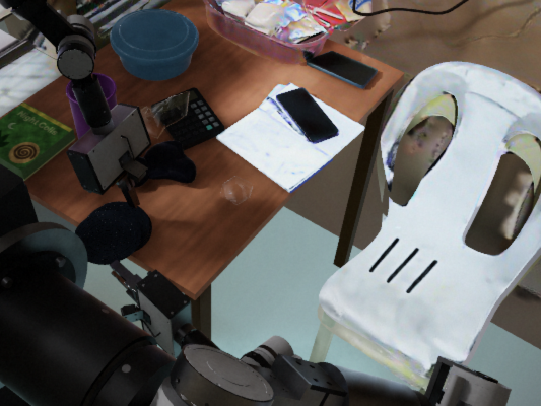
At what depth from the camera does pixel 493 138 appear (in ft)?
4.863

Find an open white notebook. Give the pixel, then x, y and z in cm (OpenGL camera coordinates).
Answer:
(262, 132), at (-1.7, 14.8, -143.0)

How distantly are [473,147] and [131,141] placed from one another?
2.602 ft

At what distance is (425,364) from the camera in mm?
1478

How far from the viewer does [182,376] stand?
23.73 inches

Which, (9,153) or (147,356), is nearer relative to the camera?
(147,356)

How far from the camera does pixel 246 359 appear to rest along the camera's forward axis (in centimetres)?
105.9

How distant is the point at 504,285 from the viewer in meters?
1.576

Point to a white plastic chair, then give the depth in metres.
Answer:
(454, 296), 1.541 metres

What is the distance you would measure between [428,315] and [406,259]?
164 millimetres

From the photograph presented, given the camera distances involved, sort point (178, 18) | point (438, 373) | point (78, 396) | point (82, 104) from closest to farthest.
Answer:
point (78, 396) < point (438, 373) < point (82, 104) < point (178, 18)

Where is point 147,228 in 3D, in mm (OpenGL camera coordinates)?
(-223, -47, -1236)

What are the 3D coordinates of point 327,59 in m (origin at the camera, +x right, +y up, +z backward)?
(0.134, 0.337, -1.601)

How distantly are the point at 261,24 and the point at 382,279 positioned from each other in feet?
2.105

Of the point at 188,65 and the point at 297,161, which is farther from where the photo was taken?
the point at 188,65

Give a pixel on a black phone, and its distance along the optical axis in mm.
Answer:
(346, 72), 1574 mm

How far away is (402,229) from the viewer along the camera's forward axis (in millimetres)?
1664

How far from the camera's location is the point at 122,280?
3.825 feet

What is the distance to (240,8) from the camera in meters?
1.576

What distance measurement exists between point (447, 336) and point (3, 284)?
1.071 m

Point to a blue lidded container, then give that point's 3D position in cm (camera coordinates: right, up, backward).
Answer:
[164,50], at (-22.7, 32.8, -146.4)
